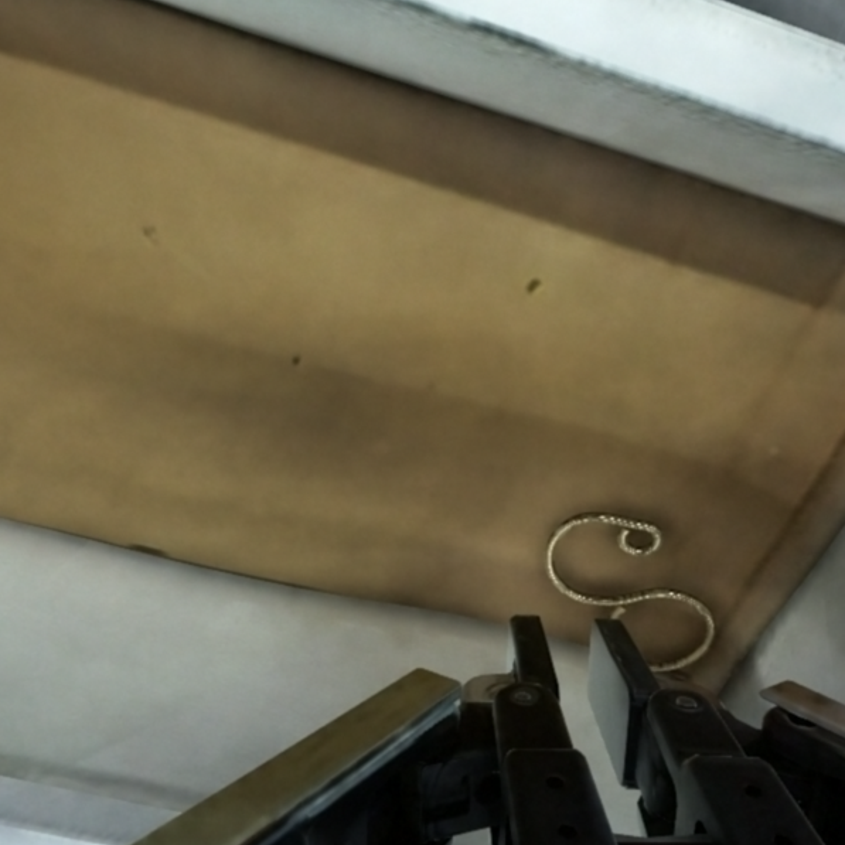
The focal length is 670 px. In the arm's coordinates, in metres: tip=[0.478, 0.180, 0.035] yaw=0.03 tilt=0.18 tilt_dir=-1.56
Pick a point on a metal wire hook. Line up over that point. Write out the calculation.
Metal wire hook: at (667, 664)
Going straight down, the gripper lands at: (541, 542)
Error right in the image ≈ 0.048 m
Error up in the image ≈ -0.045 m
Image right, in the arm's axes = (cos(yaw), sin(yaw)) = (cos(0.03), sin(0.03)) = (1.000, 0.030)
Image up, in the arm's axes = (-sin(yaw), cos(yaw)) = (-0.030, 1.000)
Move = error right × image right + error up × image up = 0.048 × (1.000, 0.030) + (-0.045) × (-0.030, 1.000) = (0.049, -0.044) m
Goal = tip + move = (0.478, 0.180) + (0.049, -0.044) = (0.527, 0.136) m
Length of the move = √(0.049² + (-0.044)²) = 0.066 m
Lined up to begin with (within 0.02 m)? 0.066 ≥ 0.02, so no
